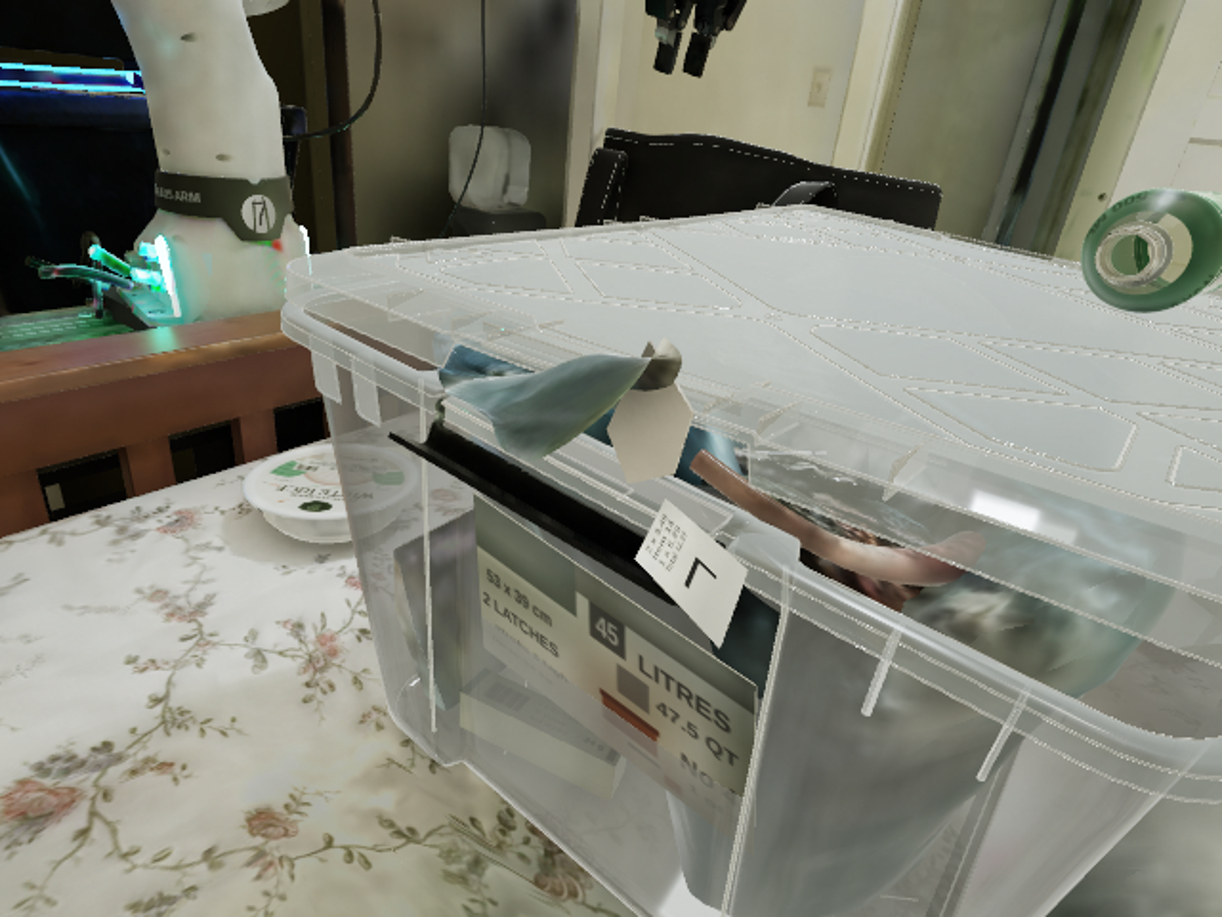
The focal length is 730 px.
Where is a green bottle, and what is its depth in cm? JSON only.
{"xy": [1169, 226], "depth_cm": 37.4}
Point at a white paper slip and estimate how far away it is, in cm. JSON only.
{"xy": [711, 566], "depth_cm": 20.0}
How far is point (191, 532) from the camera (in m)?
0.570
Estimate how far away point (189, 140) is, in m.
0.659
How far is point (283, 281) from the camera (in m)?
0.746
